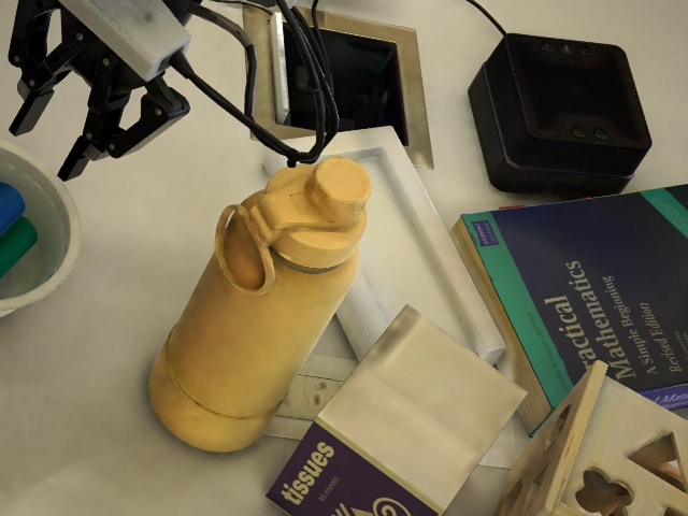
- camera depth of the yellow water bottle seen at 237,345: 1.33 m.
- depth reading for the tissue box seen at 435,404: 1.38 m.
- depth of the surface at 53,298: 1.46 m.
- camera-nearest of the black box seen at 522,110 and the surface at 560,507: The surface at 560,507.
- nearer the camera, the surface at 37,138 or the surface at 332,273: The surface at 332,273.
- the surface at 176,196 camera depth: 1.55 m.
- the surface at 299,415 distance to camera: 1.47 m.
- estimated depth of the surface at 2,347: 1.42 m.
